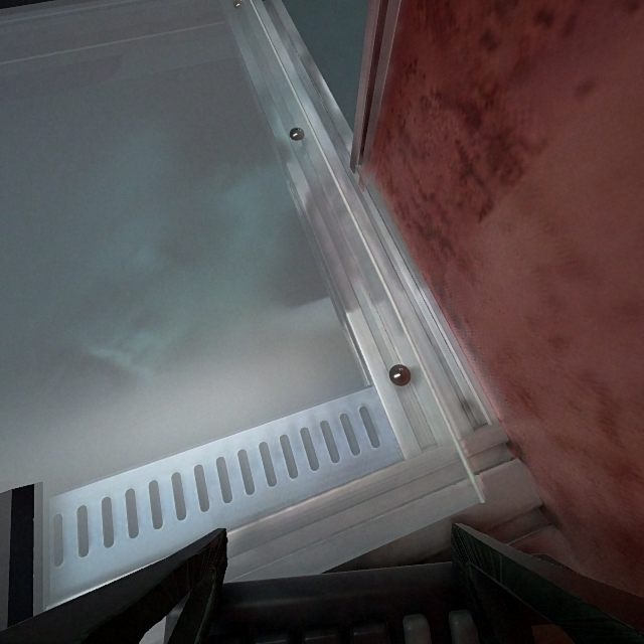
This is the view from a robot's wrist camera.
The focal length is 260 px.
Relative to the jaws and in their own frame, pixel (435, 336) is sixty-one millimetres to the right, eighty-eight millimetres up and forty-four millimetres forward.
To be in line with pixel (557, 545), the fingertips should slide ninety-nine millimetres to the right.
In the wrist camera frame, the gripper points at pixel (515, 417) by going up.
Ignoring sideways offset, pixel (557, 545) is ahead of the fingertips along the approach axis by ten millimetres.
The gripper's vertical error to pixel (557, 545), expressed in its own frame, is eight millimetres down.
